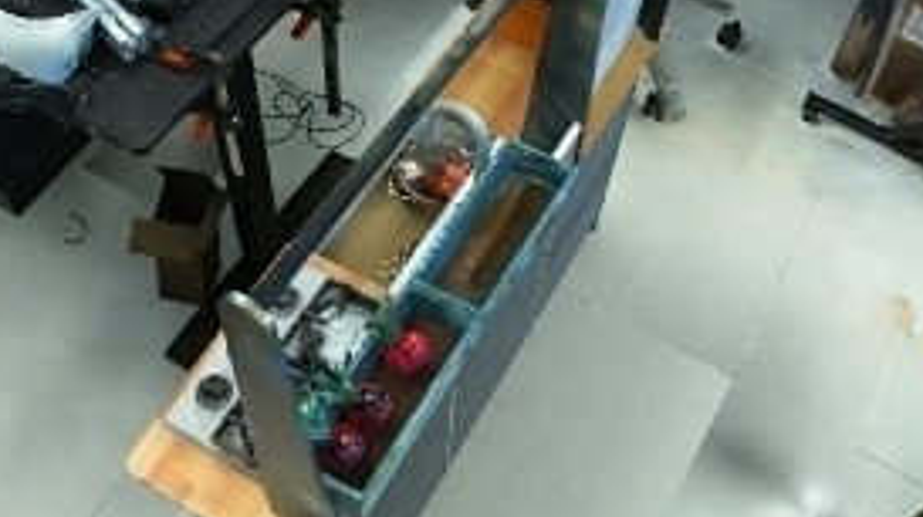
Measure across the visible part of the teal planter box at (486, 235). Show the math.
Actual size ~ 11.1 cm
Opposite edges: (453, 213), (526, 262)
Size in pixels = sqrt((526 - 453)**2 + (262 - 213)**2) = 88 px
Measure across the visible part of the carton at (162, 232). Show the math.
Actual size ~ 18.0 cm
Opposite edges: (131, 227), (219, 242)
Size in pixels = sqrt((219 - 131)**2 + (242 - 227)**2) = 89 px
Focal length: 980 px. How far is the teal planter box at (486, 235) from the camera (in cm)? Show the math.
Distance = focal length * actual size / size in pixels = 980 * 11.1 / 88 = 123.6 cm
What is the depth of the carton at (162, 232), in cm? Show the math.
Distance = focal length * actual size / size in pixels = 980 * 18.0 / 89 = 198.2 cm
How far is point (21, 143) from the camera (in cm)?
196.1
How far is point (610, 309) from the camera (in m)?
2.021
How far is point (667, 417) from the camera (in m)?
1.904
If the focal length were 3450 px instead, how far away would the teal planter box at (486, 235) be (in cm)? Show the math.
Distance = focal length * actual size / size in pixels = 3450 * 11.1 / 88 = 435.2 cm
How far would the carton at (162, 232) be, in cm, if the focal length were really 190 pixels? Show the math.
Distance = focal length * actual size / size in pixels = 190 * 18.0 / 89 = 38.4 cm
